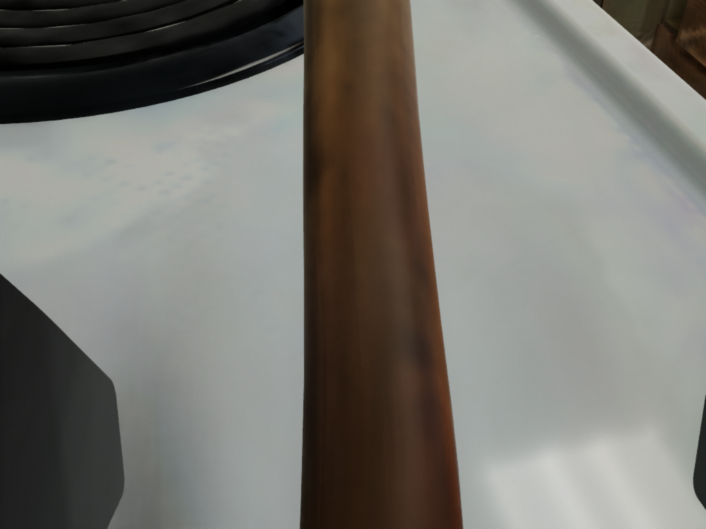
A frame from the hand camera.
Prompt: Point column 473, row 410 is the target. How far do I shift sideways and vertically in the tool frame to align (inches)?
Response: 0.7 right, then 1.4 down

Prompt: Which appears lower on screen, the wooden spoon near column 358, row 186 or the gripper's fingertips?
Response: the gripper's fingertips

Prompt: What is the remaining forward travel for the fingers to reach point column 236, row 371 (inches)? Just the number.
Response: 3.1

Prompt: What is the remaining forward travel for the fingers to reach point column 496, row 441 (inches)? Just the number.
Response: 2.5

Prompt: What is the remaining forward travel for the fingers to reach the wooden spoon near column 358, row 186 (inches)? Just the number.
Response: 0.5

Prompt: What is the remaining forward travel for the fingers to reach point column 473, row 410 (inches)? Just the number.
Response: 2.8

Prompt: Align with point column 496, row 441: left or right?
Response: right

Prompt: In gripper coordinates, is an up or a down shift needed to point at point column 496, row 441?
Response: down

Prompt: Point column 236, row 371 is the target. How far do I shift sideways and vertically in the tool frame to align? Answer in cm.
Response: 2.9 left, then 3.1 down

